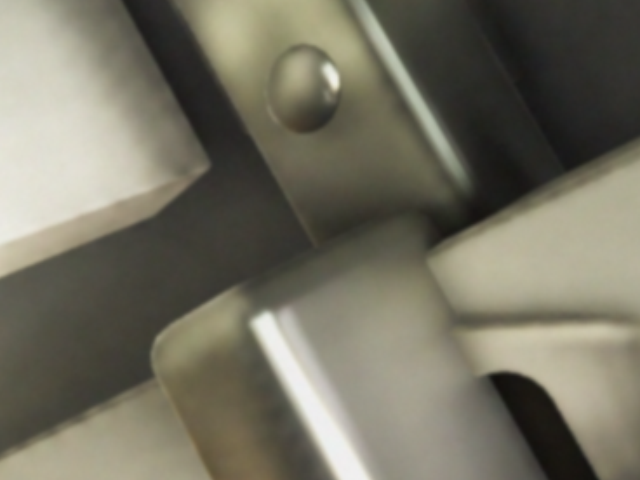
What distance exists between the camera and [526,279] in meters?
0.058

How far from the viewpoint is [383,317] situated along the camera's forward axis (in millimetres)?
55

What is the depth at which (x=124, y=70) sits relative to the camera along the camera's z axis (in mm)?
99

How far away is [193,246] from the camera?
0.119 meters

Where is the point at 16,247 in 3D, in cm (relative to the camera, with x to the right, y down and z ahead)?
(-3.6, 0.0, 8.0)

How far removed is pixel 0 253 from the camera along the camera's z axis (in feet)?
0.256

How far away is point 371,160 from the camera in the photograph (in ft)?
0.223

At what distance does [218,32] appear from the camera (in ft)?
0.239

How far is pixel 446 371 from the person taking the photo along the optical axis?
0.058m

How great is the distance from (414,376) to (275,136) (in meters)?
0.029

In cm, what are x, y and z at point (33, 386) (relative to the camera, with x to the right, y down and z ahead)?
(-7.1, 3.6, 16.5)

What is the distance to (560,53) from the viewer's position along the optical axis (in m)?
0.083

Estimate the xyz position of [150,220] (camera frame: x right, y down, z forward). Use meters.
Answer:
(-0.030, -0.004, 0.123)
